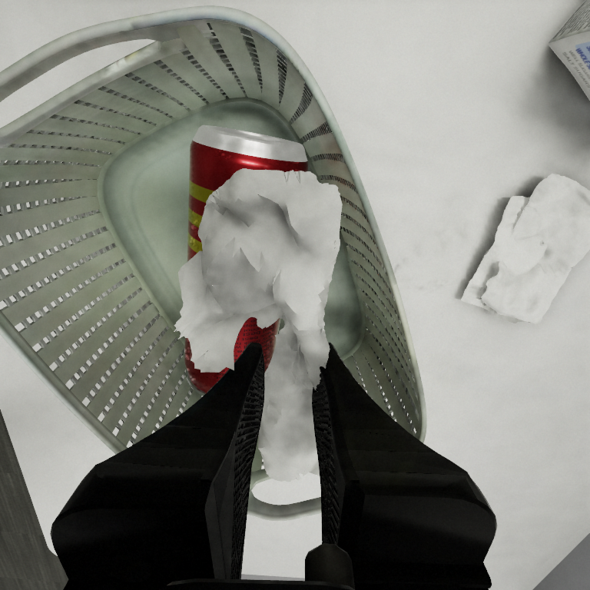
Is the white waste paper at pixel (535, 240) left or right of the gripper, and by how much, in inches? right 5.7 in
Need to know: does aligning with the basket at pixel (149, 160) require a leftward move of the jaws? yes
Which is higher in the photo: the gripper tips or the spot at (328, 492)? the gripper tips
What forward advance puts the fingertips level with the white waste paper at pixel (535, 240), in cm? 9.9 cm
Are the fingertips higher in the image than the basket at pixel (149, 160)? no
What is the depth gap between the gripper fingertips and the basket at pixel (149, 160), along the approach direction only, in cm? 10.3 cm
